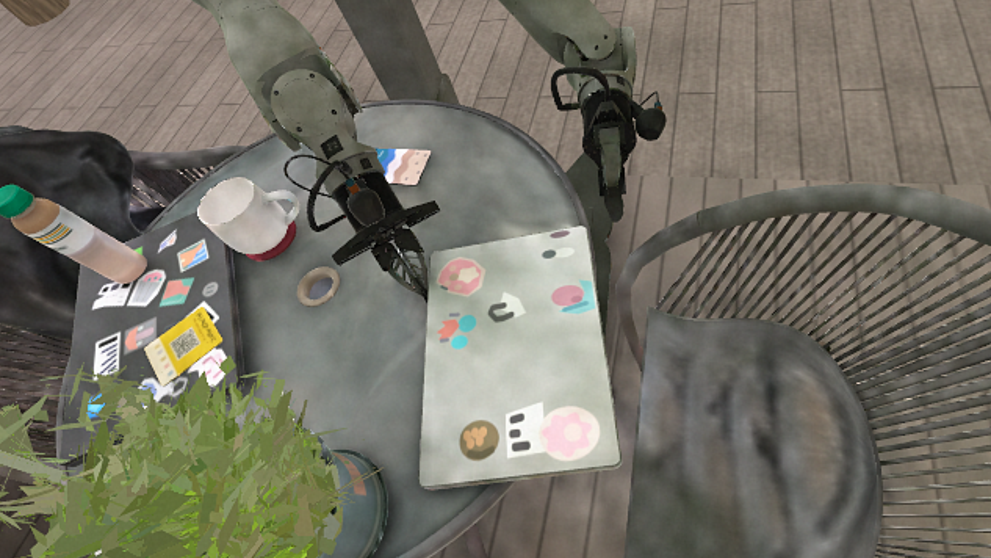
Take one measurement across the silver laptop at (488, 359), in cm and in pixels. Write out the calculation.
Real size ≈ 22.1 cm
Edge pixels: (424, 367), (605, 346)
Size in the image = √((605 − 424)² + (367 − 346)²) = 182 px
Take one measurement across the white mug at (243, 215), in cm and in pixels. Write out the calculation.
Real size ≈ 9.7 cm
Edge pixels: (226, 244), (261, 188)
Size in the image = √((261 − 226)² + (244 − 188)²) = 66 px
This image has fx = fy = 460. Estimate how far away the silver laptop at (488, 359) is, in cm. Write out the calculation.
Depth = focal length × real size / size in the image = 460 × 22.1 / 182 = 55.9 cm
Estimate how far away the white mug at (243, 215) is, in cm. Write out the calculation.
Depth = focal length × real size / size in the image = 460 × 9.7 / 66 = 67.6 cm
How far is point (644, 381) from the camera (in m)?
0.845
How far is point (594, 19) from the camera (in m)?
0.648
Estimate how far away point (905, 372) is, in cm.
68.8
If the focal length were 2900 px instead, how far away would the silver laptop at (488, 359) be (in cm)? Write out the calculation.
Depth = focal length × real size / size in the image = 2900 × 22.1 / 182 = 352.1 cm
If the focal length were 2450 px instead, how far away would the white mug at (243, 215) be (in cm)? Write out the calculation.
Depth = focal length × real size / size in the image = 2450 × 9.7 / 66 = 360.1 cm
